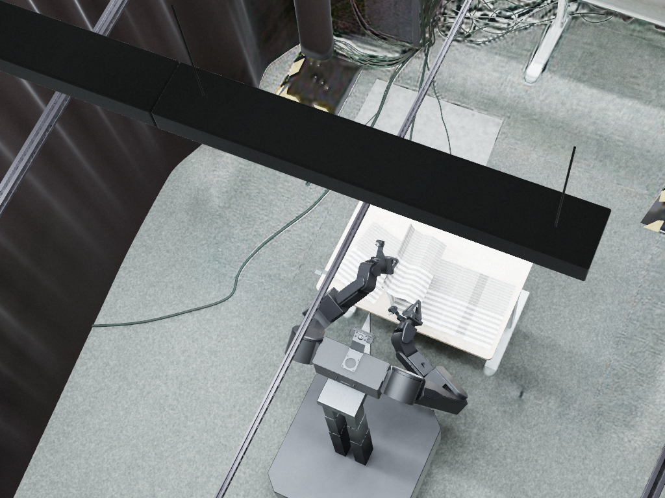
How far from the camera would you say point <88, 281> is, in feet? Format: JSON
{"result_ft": 16.9}
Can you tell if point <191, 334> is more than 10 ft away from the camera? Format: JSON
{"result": true}
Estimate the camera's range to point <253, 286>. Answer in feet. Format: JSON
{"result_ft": 17.5}
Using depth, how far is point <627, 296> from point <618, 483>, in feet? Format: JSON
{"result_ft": 2.9}
